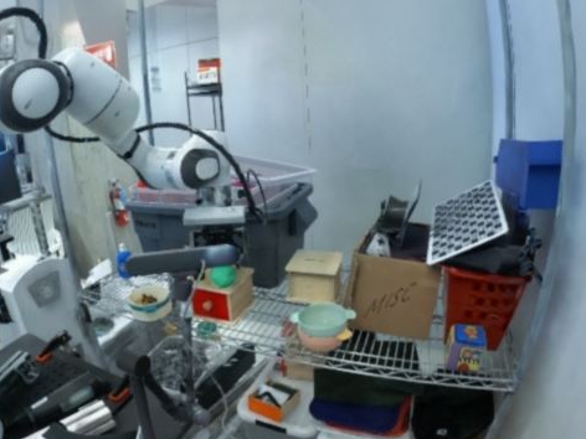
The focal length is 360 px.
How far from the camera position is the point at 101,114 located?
508mm

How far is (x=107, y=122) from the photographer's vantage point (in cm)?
52.4

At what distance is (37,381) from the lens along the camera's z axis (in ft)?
1.924

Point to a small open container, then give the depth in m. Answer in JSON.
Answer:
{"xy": [268, 412], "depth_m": 1.069}

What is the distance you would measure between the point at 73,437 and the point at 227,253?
14.18 inches

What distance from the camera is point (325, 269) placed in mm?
1000

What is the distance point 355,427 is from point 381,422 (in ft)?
0.278

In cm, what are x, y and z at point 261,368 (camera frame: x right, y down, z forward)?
(-13.2, 66.4, 150.8)

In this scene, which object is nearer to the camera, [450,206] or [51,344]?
[51,344]

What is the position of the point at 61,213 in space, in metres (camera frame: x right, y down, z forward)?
(-0.735, -0.025, 0.988)

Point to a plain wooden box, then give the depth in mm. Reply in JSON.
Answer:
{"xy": [309, 267], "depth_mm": 1019}

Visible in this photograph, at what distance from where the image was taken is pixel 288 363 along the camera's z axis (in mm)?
1250

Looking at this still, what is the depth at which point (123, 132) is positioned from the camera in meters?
0.564

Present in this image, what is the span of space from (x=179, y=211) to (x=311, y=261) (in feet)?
1.426

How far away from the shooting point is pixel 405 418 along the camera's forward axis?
1016 millimetres

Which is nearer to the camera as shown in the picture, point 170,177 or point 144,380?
point 144,380

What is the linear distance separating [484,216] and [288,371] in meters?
0.896

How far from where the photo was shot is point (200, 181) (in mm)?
725

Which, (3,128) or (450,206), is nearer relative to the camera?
(3,128)
